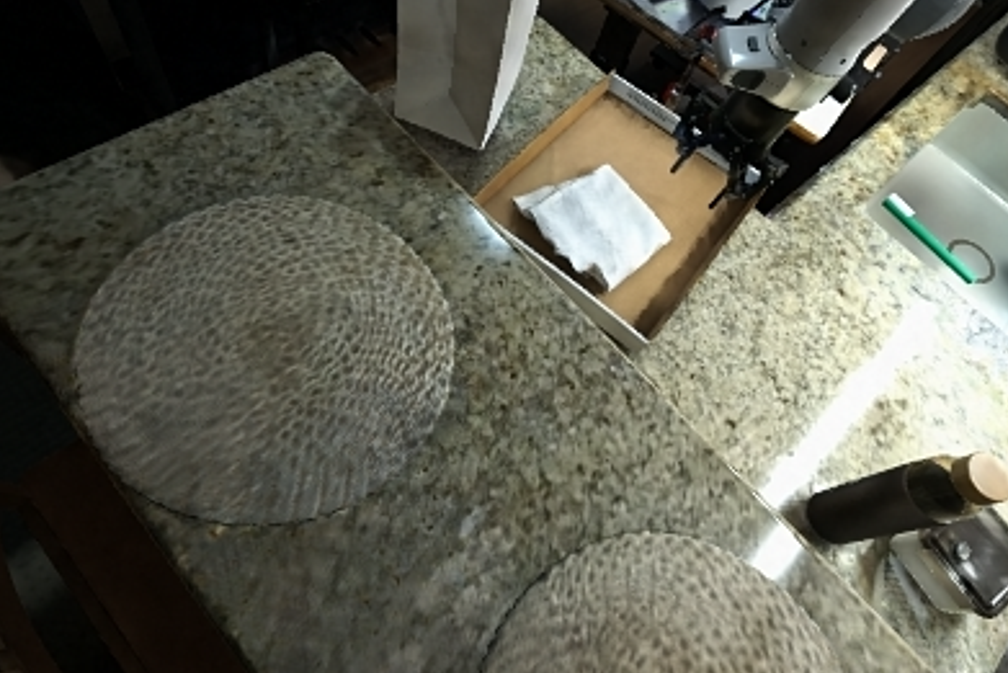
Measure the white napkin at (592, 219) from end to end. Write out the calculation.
Real span ≈ 17.4 cm
Edges: (561, 183), (636, 269)
Span in the image = √((636 − 561)² + (269 − 183)²) = 114 px
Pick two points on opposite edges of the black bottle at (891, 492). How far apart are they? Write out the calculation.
Real span ≈ 7.2 cm
Edges: (886, 469), (900, 533)
Span in the image = √((900 − 886)² + (533 − 469)²) = 66 px
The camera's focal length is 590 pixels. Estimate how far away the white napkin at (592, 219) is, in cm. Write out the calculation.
Distance = focal length × real span ÷ span in the image = 590 × 17.4 ÷ 114 = 90.1 cm
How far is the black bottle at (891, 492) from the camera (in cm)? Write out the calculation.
Distance = focal length × real span ÷ span in the image = 590 × 7.2 ÷ 66 = 64.4 cm
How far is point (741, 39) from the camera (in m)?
0.608
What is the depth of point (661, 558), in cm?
60.2
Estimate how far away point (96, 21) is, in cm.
170.7
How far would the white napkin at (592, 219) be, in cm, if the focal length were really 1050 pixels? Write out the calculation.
Distance = focal length × real span ÷ span in the image = 1050 × 17.4 ÷ 114 = 160.3 cm
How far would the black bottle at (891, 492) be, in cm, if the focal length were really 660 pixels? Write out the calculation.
Distance = focal length × real span ÷ span in the image = 660 × 7.2 ÷ 66 = 72.0 cm
